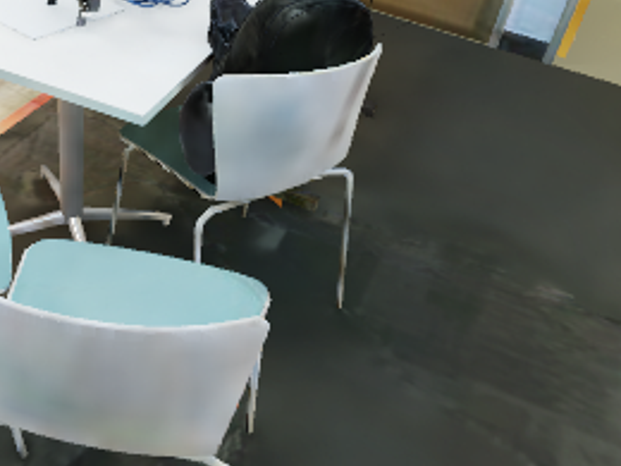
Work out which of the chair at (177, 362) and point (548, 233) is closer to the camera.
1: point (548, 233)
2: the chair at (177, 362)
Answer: 2
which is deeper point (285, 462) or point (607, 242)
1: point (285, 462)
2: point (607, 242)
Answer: 2
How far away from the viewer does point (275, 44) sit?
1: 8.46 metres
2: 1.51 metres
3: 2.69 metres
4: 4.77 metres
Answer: 2
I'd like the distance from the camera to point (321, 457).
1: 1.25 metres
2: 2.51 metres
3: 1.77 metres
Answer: 3
